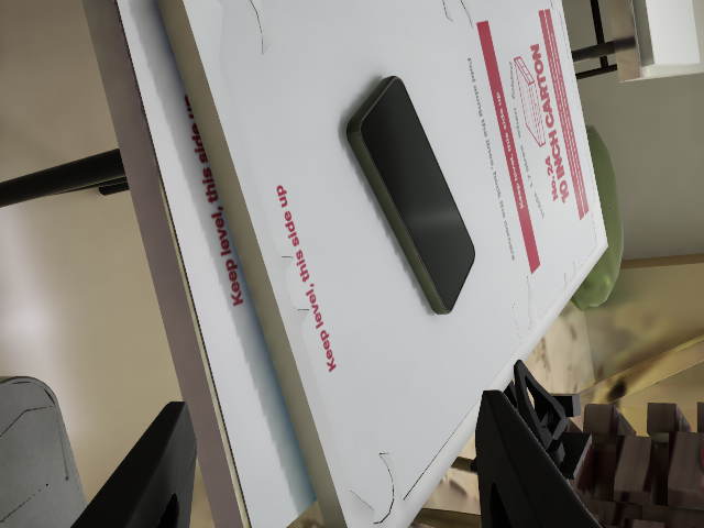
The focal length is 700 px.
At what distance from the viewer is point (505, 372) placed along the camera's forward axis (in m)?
0.627

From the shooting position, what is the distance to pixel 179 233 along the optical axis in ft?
1.161

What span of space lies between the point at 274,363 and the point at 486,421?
291 mm

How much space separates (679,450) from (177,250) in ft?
3.592

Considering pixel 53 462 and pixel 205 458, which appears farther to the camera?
pixel 53 462

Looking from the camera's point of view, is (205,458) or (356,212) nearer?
(205,458)

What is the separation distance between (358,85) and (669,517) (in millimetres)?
1015

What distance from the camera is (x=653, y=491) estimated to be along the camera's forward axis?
48.33 inches

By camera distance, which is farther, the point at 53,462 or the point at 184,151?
the point at 53,462

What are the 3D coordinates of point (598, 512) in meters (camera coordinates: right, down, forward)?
(0.427, 0.429, 1.206)

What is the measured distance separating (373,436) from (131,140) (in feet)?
0.768

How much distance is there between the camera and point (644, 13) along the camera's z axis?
1409 mm

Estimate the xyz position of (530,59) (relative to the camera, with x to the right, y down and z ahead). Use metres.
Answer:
(0.193, -0.220, 0.752)

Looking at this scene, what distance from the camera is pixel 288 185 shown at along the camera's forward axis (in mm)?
400

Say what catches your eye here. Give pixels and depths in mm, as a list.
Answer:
- black phone (376, 147): 462 mm
- die cut sheet (226, 305): 376 mm
- white rectangular block (673, 28): 1645 mm

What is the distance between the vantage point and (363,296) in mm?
453

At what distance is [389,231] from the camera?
0.487m

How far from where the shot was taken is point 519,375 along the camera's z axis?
2.100 ft
